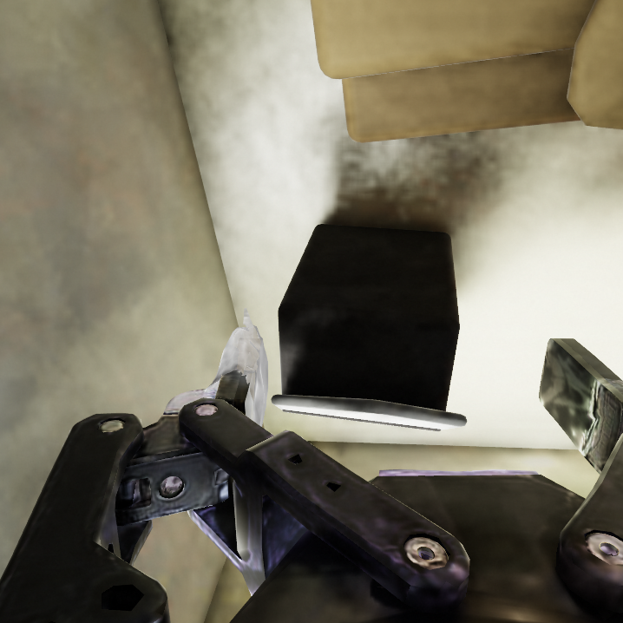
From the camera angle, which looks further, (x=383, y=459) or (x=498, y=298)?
(x=383, y=459)

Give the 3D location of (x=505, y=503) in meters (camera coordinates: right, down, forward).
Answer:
(0.034, 0.033, 0.093)

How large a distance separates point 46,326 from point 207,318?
10.4 centimetres

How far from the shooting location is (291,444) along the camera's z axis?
0.096m

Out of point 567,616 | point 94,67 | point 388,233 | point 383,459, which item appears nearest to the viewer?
point 567,616

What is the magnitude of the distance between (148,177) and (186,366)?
7.8 cm

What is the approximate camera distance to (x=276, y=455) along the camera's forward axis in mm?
93

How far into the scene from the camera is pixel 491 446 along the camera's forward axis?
29.3 centimetres

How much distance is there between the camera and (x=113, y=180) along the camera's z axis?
0.571 feet

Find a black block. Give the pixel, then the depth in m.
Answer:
(358, 357), 0.182 m

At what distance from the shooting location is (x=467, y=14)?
0.303ft

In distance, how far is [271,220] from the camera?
245mm

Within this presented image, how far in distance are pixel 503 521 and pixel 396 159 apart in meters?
0.164

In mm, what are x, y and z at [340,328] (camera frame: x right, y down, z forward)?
(10, 6, 177)

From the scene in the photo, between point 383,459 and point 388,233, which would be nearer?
point 388,233

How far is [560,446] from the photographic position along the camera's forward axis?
284 mm

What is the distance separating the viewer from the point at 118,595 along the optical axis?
7.3cm

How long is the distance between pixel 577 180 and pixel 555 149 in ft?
0.053
